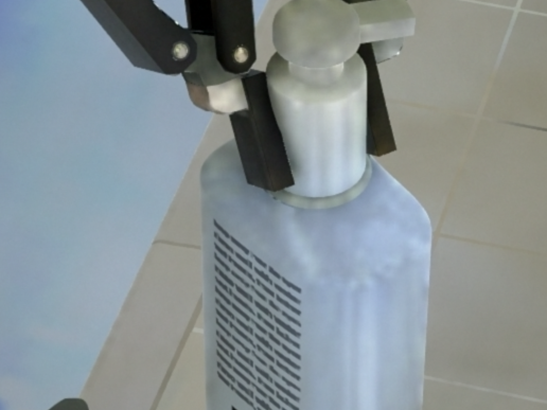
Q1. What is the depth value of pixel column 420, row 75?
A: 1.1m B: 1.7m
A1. B

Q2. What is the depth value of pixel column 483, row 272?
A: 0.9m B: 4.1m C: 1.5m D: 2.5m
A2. C

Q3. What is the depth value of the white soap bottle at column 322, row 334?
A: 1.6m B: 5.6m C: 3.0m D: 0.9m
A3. D

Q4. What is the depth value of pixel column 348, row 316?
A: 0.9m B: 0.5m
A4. A

